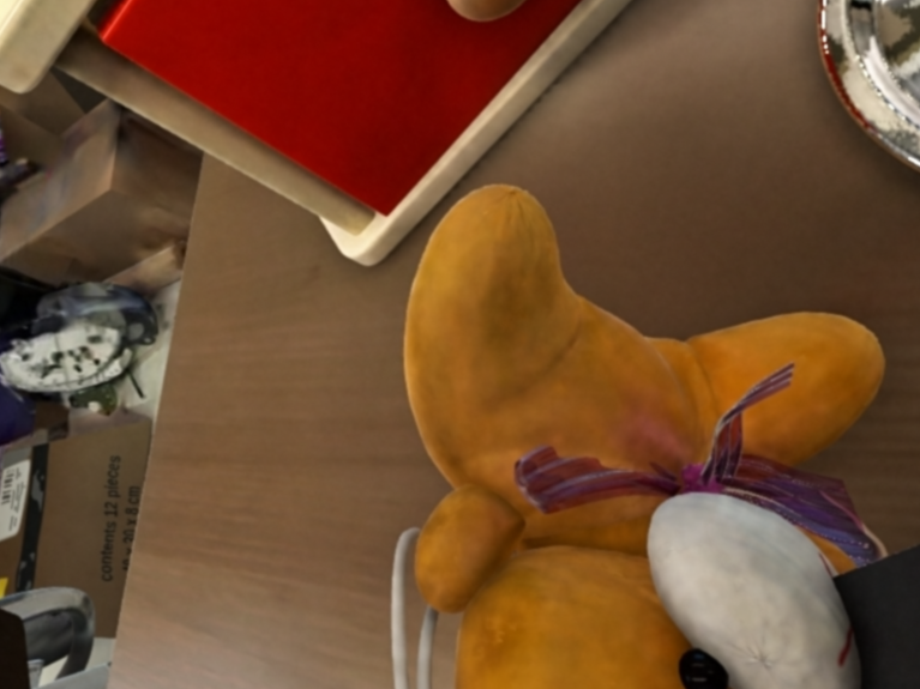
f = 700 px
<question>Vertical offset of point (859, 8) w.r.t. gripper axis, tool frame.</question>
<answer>Move 8.4 cm up.</answer>
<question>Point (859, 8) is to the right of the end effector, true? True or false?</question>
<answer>True.</answer>
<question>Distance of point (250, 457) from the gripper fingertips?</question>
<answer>Around 14.2 cm to point (250, 457).</answer>
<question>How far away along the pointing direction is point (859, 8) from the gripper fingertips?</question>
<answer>7.8 cm ahead.</answer>
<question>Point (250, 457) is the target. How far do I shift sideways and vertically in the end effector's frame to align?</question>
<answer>Move the gripper 4.0 cm left and 2.8 cm down.</answer>
